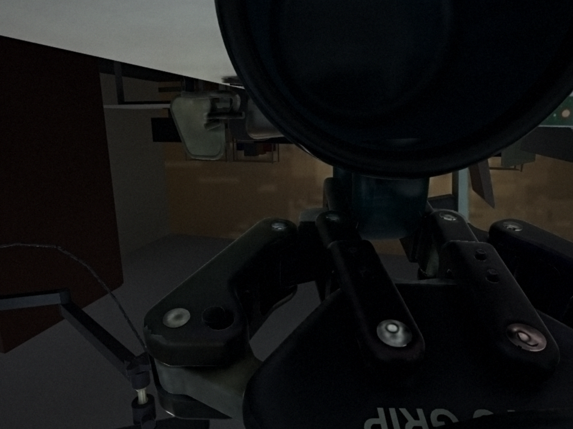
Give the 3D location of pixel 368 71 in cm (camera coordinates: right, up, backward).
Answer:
(3.9, 6.8, -17.8)

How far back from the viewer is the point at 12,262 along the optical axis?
4.165ft

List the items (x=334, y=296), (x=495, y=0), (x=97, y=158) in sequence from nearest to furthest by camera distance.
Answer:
(x=334, y=296), (x=495, y=0), (x=97, y=158)

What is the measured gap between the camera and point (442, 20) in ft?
0.559

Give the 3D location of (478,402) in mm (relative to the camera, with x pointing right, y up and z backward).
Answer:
(34, -33, -65)

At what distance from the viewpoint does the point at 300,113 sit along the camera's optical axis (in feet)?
0.362

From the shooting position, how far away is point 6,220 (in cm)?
124.1

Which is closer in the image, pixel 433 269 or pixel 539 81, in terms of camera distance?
pixel 539 81

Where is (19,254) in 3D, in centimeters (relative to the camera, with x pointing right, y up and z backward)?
(-93.1, -13.8, -129.2)

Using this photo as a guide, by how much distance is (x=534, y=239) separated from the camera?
11.1 cm

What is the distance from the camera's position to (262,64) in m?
0.105

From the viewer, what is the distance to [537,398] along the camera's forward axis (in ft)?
0.215

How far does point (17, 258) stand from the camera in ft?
4.224

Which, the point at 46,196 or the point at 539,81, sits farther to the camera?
the point at 46,196

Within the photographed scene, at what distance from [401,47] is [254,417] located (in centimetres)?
16.9

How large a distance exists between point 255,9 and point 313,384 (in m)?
0.109

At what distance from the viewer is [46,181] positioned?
1372 mm

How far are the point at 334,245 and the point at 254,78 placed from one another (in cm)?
5.0

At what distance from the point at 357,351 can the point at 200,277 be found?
0.140 feet

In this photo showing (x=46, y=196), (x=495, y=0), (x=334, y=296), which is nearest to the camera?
(x=334, y=296)

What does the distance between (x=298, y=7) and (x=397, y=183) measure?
0.339ft

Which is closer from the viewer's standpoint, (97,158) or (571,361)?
(571,361)

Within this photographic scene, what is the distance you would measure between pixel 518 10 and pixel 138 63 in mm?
581
